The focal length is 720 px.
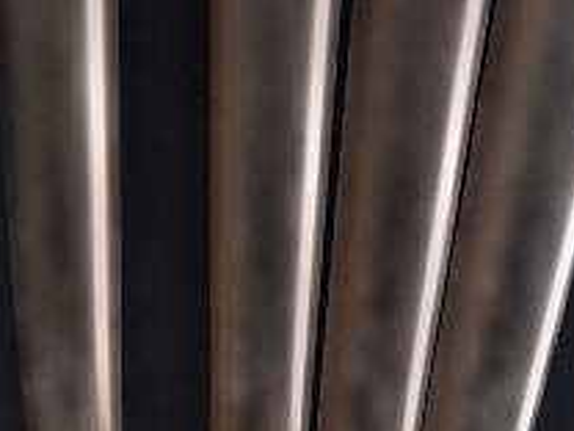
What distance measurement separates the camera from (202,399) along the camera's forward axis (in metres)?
0.107

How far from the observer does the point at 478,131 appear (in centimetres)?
9.3

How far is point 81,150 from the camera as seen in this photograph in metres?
0.077

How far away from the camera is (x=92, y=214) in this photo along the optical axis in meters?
0.080

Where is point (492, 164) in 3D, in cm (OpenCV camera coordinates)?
(2.3, -0.5, 9.1)

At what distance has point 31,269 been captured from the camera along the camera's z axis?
0.081 m

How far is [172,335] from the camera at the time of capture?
0.102 m

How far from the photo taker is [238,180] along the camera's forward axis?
83mm

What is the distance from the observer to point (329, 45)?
8.1 centimetres

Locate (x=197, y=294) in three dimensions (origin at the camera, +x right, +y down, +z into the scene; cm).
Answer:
(-1.3, 1.1, 10.0)

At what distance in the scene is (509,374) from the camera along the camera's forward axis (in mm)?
99
